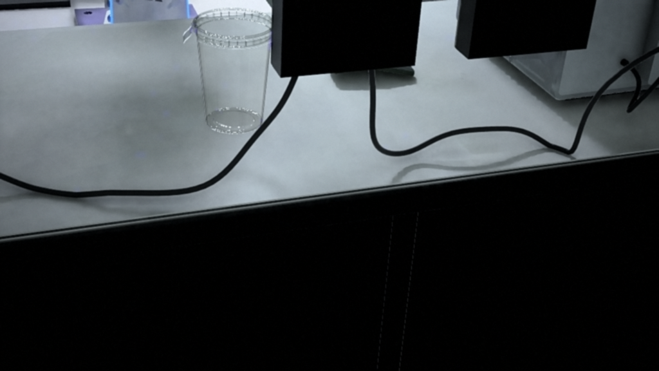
sensor-to-clear cup seen at column 222, row 40 distance - 1.08 m
the clear cup seen at column 222, row 40 to point column 192, row 343 dist - 0.35 m
distance from camera to point column 29, row 48 - 1.36 m
depth at point column 192, row 343 - 1.09 m
point column 293, row 355 vs point column 197, row 2 farther - point column 197, row 2
depth of point column 457, row 120 - 1.23 m
